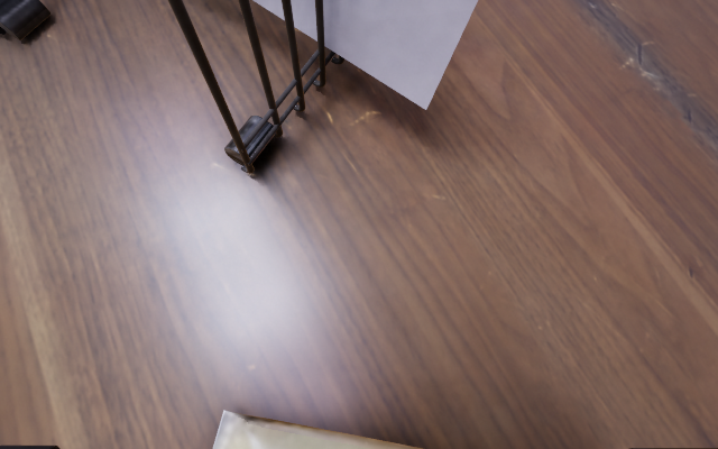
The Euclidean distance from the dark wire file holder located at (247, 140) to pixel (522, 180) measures 142 mm.
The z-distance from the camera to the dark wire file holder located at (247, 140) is 164 mm.
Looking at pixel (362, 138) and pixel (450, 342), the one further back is pixel (362, 138).
